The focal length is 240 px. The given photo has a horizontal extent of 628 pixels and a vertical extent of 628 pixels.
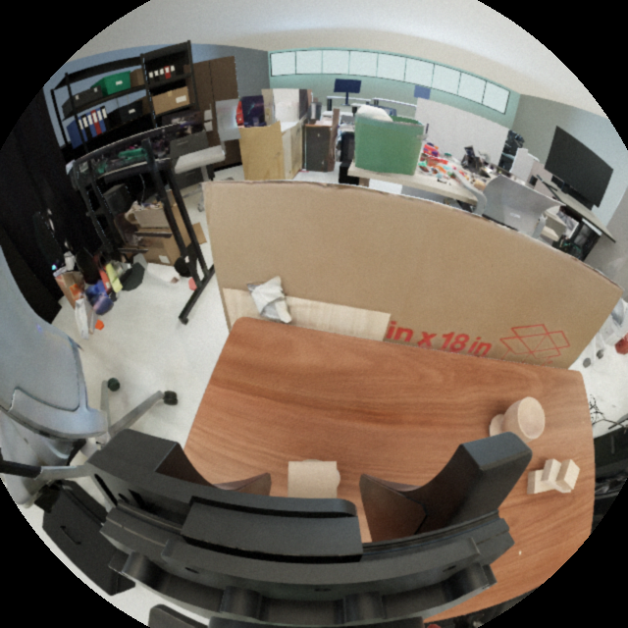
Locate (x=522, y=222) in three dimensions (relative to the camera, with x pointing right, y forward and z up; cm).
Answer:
(110.5, 89.3, 48.6)

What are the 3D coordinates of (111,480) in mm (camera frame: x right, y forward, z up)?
(-42, 30, -35)

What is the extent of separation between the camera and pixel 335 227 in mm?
227

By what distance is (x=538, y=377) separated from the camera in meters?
0.243

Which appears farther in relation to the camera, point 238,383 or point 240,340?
point 240,340

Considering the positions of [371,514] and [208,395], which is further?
[208,395]

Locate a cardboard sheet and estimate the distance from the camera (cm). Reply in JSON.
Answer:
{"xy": [417, 268], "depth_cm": 23.5}

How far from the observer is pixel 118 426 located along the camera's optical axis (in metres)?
0.699

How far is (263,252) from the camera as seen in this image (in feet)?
0.864

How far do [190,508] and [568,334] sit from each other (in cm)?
44.8

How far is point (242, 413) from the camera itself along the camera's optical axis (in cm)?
23.4

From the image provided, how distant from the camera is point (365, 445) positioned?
0.703 feet

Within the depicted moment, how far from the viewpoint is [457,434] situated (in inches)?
8.41

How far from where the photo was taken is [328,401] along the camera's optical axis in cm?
24.4

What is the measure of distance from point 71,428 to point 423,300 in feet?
2.451

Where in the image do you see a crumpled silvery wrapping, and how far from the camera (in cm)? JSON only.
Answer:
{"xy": [267, 302], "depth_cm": 29.6}

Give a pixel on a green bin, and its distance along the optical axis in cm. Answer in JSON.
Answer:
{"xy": [398, 145], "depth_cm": 92.0}

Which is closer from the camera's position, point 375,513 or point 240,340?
point 375,513

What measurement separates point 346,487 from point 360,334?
18.4 cm

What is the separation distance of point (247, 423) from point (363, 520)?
0.501ft
